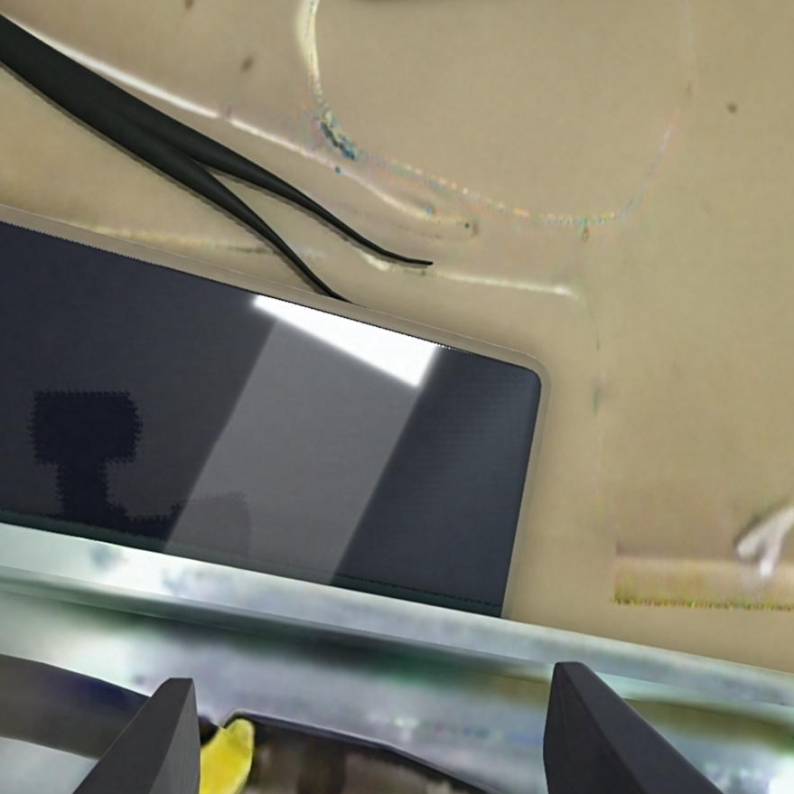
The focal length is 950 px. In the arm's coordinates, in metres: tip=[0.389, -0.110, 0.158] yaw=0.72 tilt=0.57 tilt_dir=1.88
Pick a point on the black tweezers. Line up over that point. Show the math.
Black tweezers: at (135, 135)
Spot straight below the gripper: (242, 578)
Gap right in the image ≈ -0.021 m
Gap up in the image ≈ 0.096 m
Image right, in the arm's axes = (cos(yaw), sin(yaw)) = (cos(0.72), sin(0.72)) = (0.752, 0.659)
Image up, in the arm's axes = (-sin(yaw), cos(yaw)) = (-0.659, 0.752)
Move = gap right × image right + gap up × image up = -0.021 × (0.752, 0.659) + 0.096 × (-0.659, 0.752) = (-0.079, 0.058) m
New position = tip + move = (0.389, -0.110) + (-0.079, 0.058) = (0.310, -0.052) m
Distance to move = √((-0.079)² + 0.058²) = 0.098 m
Lined up to begin with (within 0.02 m)? 0.098 ≥ 0.02, so no
